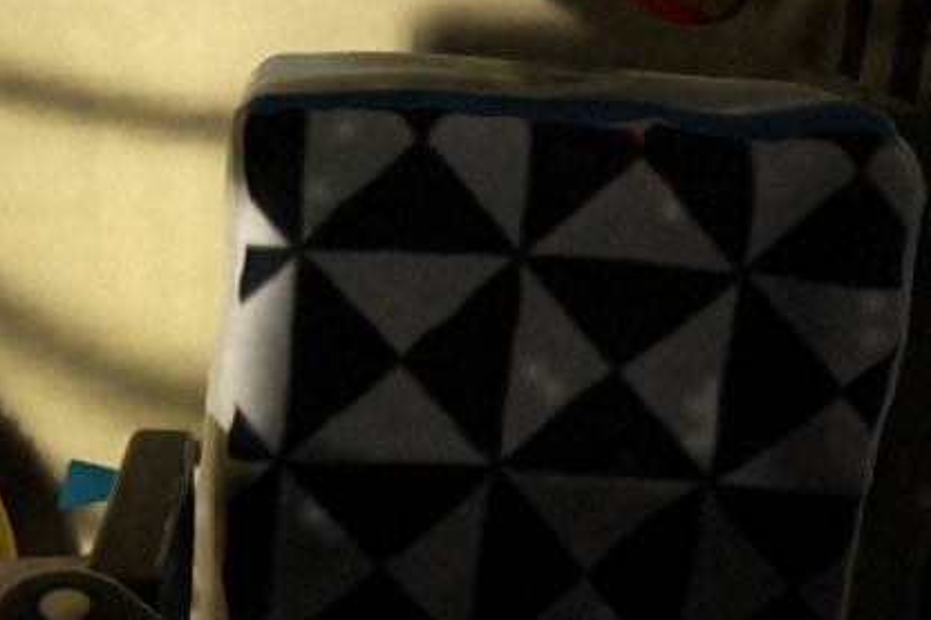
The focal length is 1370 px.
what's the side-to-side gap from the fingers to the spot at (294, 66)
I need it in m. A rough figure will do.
Left by 0.03m.

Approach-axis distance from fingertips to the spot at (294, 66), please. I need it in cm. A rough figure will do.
3cm.

